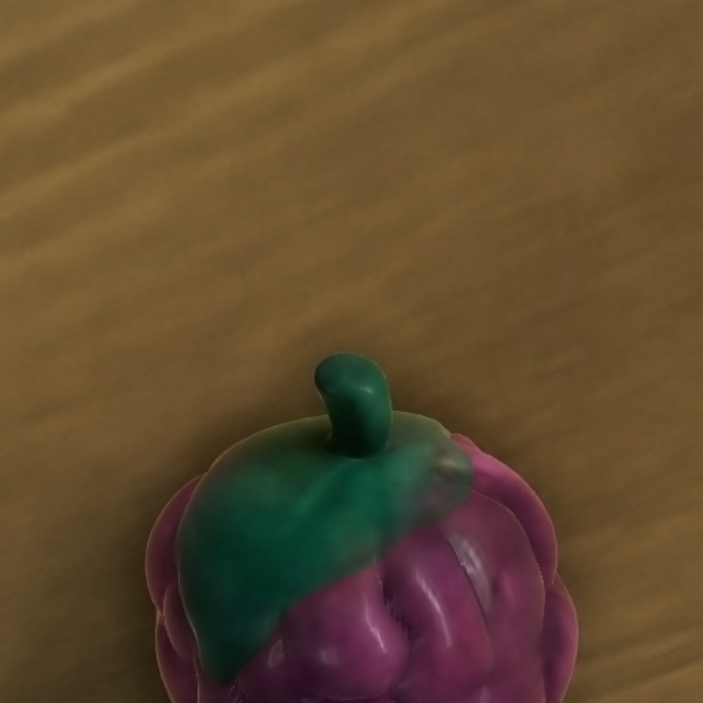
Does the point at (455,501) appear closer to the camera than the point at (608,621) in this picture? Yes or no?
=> Yes.
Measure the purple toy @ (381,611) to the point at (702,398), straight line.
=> 6.2 cm.
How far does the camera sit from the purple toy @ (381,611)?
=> 14.5 cm.
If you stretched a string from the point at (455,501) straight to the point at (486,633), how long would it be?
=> 1.3 cm.
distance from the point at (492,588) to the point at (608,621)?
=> 5.0 cm.
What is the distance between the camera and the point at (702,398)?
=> 19.0 cm.
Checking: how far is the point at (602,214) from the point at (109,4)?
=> 6.1 cm.
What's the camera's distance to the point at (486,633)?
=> 15.1 cm.
